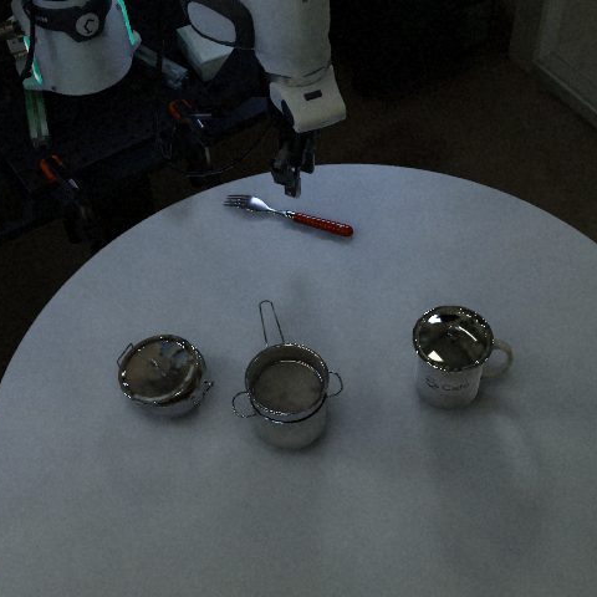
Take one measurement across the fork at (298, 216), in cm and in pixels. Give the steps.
Physical span ≈ 19.3 cm
Edge pixels: (226, 198), (353, 230)
Apparent span = √((353 - 226)² + (230 - 198)²) = 131 px
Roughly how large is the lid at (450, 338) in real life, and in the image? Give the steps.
Physical span ≈ 9.8 cm
Edge pixels: (411, 338), (493, 338)
Apparent span = 493 - 411 = 82 px
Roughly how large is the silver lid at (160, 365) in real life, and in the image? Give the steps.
Physical span ≈ 10.0 cm
Edge pixels: (128, 397), (186, 340)
Apparent span = √((186 - 128)² + (397 - 340)²) = 81 px
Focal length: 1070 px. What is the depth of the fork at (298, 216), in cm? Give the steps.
Distance from the camera = focal length · physical span / apparent span = 1070 · 19.3 / 131 = 157.6 cm
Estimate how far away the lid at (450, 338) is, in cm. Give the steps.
Distance from the camera = focal length · physical span / apparent span = 1070 · 9.8 / 82 = 127.9 cm
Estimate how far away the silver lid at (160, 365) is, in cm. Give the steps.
Distance from the camera = focal length · physical span / apparent span = 1070 · 10.0 / 81 = 132.1 cm
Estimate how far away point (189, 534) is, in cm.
123.2
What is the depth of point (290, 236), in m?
1.500
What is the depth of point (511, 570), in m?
1.209
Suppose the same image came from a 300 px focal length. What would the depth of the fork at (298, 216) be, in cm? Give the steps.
Distance from the camera = focal length · physical span / apparent span = 300 · 19.3 / 131 = 44.2 cm
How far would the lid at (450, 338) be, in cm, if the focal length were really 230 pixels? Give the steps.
Distance from the camera = focal length · physical span / apparent span = 230 · 9.8 / 82 = 27.5 cm
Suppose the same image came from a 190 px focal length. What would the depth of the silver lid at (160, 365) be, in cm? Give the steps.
Distance from the camera = focal length · physical span / apparent span = 190 · 10.0 / 81 = 23.5 cm
